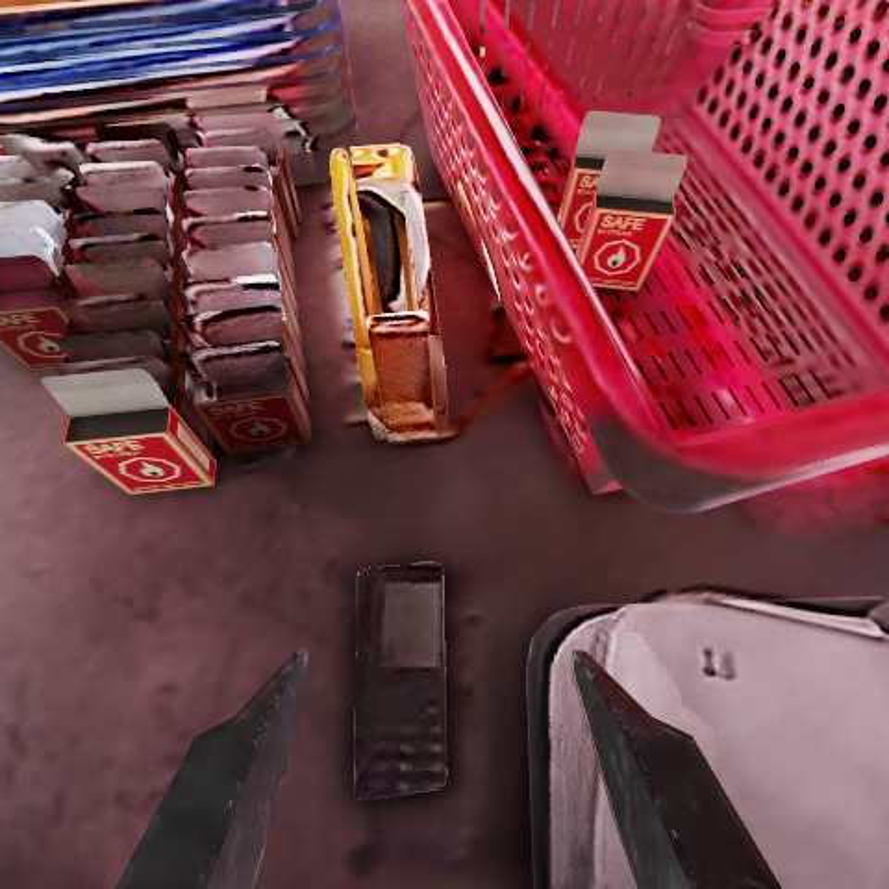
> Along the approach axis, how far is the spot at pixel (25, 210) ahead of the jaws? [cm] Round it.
29
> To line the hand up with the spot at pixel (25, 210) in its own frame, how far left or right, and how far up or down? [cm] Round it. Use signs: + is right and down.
(-29, -14)
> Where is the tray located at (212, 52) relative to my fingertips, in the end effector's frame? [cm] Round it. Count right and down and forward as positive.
(-16, -25, +33)
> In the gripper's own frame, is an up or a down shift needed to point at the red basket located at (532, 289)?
up
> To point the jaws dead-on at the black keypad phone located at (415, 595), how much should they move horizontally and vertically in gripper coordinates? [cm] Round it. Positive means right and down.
(-1, +9)
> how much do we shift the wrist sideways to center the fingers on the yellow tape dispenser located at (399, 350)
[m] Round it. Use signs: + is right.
-0.02
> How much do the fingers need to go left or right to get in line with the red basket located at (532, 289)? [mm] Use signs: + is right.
+43
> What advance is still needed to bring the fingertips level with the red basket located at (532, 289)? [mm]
128
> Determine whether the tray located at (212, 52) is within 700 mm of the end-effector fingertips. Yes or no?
Yes.
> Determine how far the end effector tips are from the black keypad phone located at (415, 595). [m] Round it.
0.19
